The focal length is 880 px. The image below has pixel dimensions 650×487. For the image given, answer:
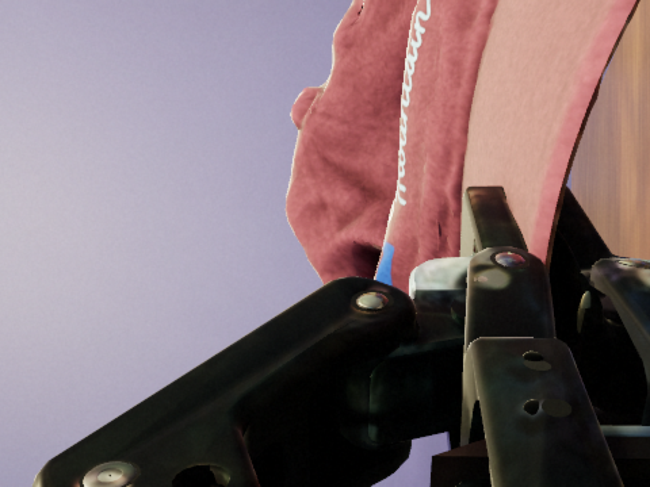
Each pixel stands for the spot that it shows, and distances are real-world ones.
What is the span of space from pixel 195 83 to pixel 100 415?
0.320m

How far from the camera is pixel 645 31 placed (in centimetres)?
46.2

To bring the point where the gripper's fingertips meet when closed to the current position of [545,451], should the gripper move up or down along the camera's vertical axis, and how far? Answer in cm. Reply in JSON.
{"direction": "down", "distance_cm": 2.2}

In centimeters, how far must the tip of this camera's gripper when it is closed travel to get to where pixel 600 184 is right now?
44.3

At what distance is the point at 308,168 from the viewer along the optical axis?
314 mm

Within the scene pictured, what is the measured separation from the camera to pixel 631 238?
468 millimetres

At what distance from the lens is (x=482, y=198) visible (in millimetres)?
159

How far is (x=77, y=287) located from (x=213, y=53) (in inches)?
10.03

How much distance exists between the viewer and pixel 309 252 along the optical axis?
0.304m

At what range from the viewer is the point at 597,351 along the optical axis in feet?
0.420

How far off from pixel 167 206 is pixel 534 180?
0.691 m

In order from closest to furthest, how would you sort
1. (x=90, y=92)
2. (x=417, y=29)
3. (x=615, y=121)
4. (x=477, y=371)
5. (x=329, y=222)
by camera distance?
(x=477, y=371), (x=417, y=29), (x=329, y=222), (x=615, y=121), (x=90, y=92)

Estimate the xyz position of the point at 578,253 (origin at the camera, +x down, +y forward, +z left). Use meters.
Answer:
(0.002, 0.139, -0.040)

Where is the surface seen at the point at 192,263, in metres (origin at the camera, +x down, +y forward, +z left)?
(0.018, 0.793, 0.120)

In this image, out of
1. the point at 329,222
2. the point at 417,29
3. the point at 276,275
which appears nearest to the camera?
the point at 417,29

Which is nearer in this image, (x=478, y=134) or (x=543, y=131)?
(x=543, y=131)

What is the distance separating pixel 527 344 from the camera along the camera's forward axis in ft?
0.337

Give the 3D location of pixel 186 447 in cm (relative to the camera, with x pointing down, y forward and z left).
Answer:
(2.1, 9.2, 1.5)

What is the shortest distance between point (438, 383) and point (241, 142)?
0.704m

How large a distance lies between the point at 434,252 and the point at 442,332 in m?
0.095

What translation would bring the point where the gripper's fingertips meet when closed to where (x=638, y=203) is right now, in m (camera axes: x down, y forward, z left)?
(-0.018, 0.284, -0.126)

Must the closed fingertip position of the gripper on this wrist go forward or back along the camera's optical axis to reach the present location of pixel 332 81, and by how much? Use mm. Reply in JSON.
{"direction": "forward", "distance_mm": 136}

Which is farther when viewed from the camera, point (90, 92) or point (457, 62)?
point (90, 92)

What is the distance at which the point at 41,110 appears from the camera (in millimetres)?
848

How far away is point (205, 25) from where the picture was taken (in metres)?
0.843

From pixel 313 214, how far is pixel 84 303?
542 mm
